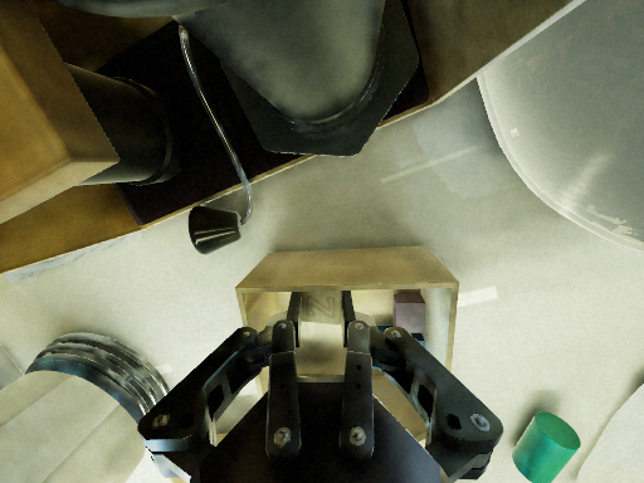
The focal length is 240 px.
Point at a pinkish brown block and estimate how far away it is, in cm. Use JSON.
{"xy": [408, 305], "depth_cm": 18.5}
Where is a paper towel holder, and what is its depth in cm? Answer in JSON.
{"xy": [131, 403], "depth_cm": 24.9}
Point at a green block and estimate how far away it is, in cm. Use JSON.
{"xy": [538, 448], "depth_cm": 20.5}
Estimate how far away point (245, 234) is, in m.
0.205
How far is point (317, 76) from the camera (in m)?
0.075
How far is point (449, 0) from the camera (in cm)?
9.7
